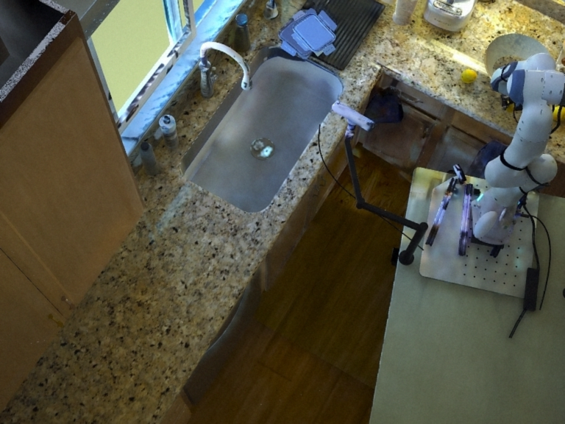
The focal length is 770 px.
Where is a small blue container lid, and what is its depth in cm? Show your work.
Pixel: (314, 30)
Edge pixels: (292, 29), (333, 32)
Apparent size = √((333 - 292)² + (32 - 29)²) = 41 px
Real size ≈ 17.6 cm
Distance = focal length × real size / apparent size = 770 × 17.6 / 41 = 330.5 cm
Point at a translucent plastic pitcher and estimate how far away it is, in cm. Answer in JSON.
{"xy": [401, 18], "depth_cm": 340.9}
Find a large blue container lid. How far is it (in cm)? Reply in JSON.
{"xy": [289, 43], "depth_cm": 336.9}
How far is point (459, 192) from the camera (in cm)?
312.7
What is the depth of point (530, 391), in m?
2.848
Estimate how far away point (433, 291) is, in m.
2.980
